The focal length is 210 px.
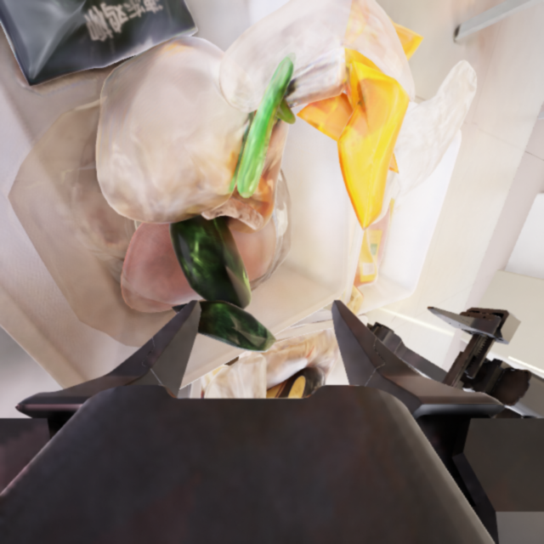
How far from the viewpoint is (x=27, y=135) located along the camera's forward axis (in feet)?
0.75

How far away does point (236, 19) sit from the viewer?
29.9 cm

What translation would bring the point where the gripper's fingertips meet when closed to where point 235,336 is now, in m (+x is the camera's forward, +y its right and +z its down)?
(0.039, -0.027, 0.032)

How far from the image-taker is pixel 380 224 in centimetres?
57.5

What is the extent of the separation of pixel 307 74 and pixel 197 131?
90mm

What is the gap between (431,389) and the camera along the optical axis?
74mm

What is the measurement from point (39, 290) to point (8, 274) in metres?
0.03

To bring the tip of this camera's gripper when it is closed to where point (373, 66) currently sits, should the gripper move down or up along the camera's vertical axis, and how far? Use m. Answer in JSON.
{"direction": "up", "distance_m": 0.163}

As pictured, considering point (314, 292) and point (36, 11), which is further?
point (314, 292)

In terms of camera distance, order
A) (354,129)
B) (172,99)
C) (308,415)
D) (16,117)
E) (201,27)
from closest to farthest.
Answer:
(308,415)
(354,129)
(172,99)
(16,117)
(201,27)

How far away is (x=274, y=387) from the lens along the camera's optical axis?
0.41 meters

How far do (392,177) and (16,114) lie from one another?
1.789 feet

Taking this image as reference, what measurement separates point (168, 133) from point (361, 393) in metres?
0.22

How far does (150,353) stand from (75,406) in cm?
3.2

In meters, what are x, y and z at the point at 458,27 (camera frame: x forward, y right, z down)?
(0.549, 0.483, -0.632)

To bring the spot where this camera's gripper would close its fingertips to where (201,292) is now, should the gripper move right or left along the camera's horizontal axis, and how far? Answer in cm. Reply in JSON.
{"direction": "left", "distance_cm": 7.2}

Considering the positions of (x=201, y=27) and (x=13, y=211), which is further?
(x=201, y=27)

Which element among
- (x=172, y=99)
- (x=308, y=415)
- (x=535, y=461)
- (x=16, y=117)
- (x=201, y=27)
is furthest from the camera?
(x=201, y=27)

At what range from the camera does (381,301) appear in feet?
1.76

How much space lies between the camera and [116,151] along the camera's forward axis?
186mm

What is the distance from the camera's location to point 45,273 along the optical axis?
19.5 cm

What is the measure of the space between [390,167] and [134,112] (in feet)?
0.74

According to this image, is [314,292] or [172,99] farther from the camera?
[314,292]

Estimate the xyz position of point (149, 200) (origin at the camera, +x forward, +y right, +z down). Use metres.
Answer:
(0.194, -0.112, -0.066)

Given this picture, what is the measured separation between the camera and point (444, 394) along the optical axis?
70 millimetres

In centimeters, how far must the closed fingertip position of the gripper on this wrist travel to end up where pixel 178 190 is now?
13.5

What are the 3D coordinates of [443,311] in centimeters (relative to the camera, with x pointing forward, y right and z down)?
(30.8, 24.8, 5.7)
